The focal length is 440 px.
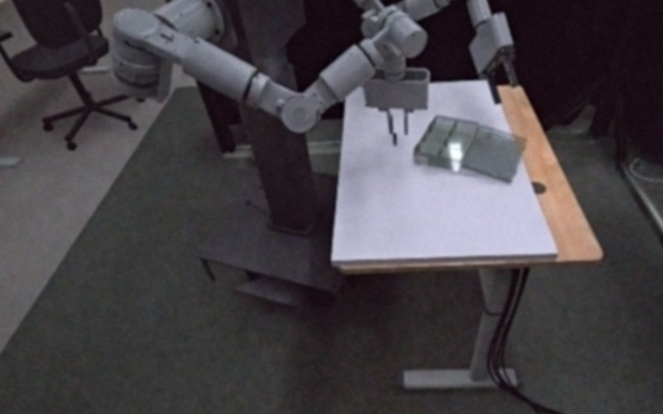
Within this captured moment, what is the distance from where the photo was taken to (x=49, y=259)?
215.7cm

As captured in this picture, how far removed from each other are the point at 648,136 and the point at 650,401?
1294 mm

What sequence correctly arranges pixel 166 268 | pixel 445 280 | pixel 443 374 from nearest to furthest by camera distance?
1. pixel 443 374
2. pixel 445 280
3. pixel 166 268

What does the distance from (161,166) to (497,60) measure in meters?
2.00

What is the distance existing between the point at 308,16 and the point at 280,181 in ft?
3.80

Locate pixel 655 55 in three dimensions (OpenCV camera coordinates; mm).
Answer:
(1462, -680, 1936)

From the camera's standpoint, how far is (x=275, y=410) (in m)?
1.45

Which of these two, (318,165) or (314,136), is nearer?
(318,165)

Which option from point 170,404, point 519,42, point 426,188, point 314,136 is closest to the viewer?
point 426,188

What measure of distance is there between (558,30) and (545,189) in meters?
1.47

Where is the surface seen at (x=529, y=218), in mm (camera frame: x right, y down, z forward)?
(470, 27, 1012)

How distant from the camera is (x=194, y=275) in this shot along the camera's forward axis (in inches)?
76.96

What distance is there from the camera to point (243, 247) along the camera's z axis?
64.45 inches

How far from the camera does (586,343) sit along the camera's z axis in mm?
1463

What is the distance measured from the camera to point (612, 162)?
2150mm

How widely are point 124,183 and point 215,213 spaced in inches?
25.22

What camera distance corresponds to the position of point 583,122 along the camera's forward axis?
244.0 centimetres

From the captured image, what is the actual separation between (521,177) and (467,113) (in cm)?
33.8

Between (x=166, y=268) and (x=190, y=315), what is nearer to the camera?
(x=190, y=315)

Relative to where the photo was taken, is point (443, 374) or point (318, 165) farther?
point (318, 165)

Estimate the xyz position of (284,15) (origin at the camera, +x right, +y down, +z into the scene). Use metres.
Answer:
(-0.121, -0.505, 1.230)

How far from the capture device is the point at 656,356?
4.559ft

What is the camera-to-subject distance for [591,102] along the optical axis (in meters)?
2.41
